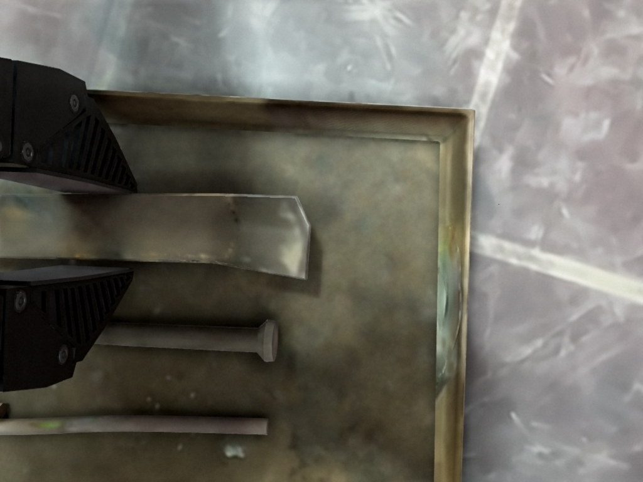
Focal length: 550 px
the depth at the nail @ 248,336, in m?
0.209 m from the camera.
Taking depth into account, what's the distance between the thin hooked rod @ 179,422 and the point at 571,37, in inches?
Around 8.6 in.
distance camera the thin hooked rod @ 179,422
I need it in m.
Roughly 0.214 m from the viewpoint.
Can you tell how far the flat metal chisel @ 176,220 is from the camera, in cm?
19.5 cm from the camera.
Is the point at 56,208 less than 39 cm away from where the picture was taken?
yes
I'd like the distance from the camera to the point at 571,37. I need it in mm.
I'd say 221 mm.
